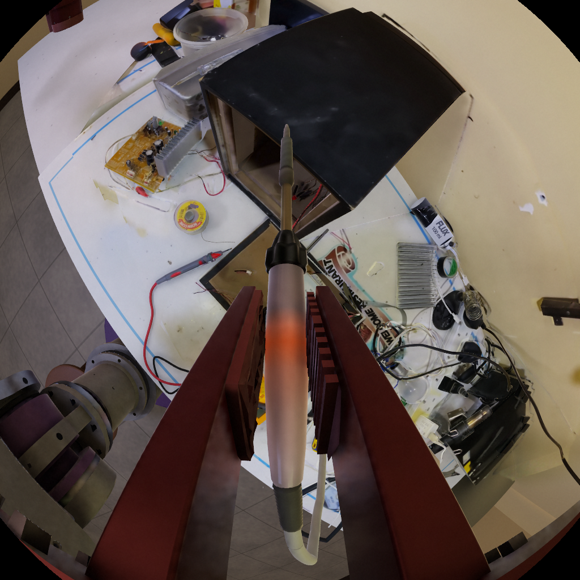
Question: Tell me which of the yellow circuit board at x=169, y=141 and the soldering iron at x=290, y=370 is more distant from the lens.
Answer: yellow circuit board

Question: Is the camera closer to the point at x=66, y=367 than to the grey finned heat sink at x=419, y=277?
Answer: No

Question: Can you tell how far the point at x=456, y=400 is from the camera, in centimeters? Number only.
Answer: 45.6

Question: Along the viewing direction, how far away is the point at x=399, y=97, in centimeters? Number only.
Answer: 17.3

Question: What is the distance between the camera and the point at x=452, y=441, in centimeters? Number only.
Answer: 34.8

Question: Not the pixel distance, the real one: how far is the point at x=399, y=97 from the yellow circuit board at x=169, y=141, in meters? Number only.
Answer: 0.310

